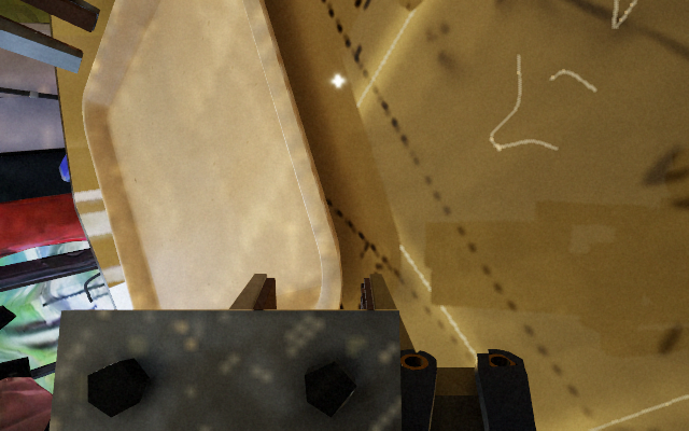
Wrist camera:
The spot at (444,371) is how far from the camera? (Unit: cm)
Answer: 10.1cm
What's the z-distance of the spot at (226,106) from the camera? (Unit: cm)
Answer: 24.2cm
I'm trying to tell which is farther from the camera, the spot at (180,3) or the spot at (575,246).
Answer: the spot at (180,3)
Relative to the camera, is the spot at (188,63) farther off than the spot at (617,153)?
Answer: yes
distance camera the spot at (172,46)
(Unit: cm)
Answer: 27.9cm
